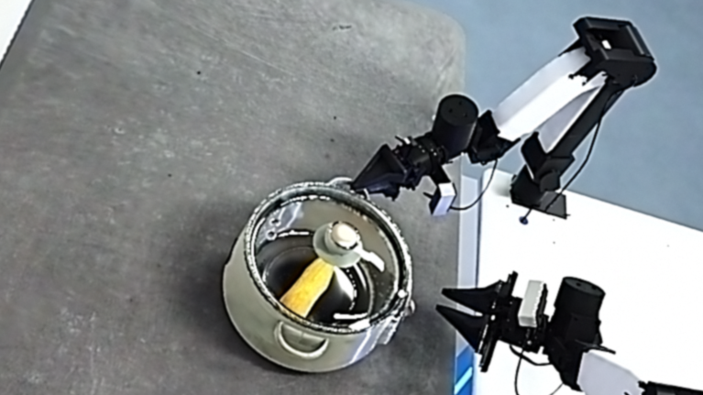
Query: From the camera, how far is the grey-green pot at pixel (x=322, y=356)?
1: 1.3 m
2: 2.0 m
Result: 1
Query: From this photo, how wide is the clear lid at pixel (x=342, y=243)?
1: 0.2 m
2: 0.5 m
Result: 1
